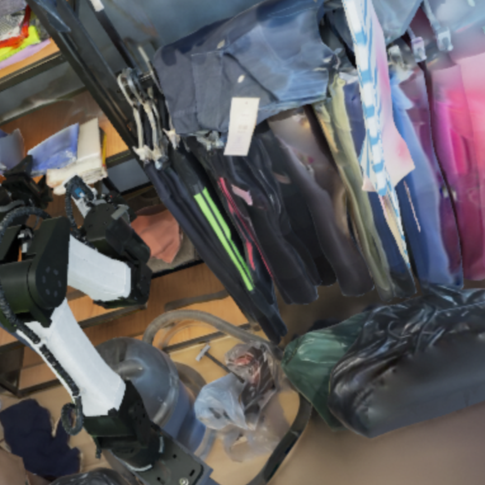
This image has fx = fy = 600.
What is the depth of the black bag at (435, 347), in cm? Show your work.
True span ≈ 31.8 cm
Endpoints: (419, 296), (456, 409)
Span in pixels = sqrt((456 - 419)^2 + (409 - 296)^2) = 119 px
Depth = focal length * true span / span in pixels = 600 * 31.8 / 119 = 160.3 cm
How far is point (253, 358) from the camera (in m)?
2.007
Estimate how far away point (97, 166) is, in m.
1.401
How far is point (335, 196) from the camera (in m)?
1.376
